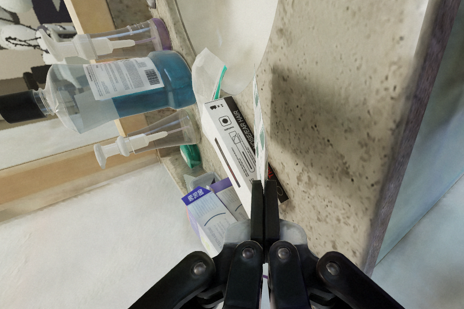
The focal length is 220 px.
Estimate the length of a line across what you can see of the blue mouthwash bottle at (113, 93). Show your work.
Physical span ≈ 10.1 cm
Edge pixels: (110, 61), (117, 119)
Apparent span = √((117 − 110)² + (119 − 61)²) = 58 px
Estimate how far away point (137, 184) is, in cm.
57.9
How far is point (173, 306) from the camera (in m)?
0.07
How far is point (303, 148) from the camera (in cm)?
21.8
